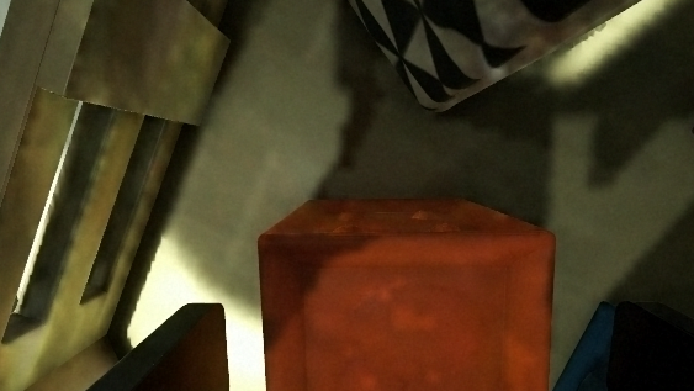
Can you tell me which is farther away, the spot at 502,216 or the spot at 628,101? the spot at 628,101
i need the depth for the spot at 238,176 roughly 10.9 cm
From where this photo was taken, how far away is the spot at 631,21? roughly 9.7 cm
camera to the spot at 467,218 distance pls roughly 8.3 cm
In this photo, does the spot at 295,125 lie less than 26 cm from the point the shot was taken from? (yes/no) yes
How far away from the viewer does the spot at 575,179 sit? roughly 10.3 cm
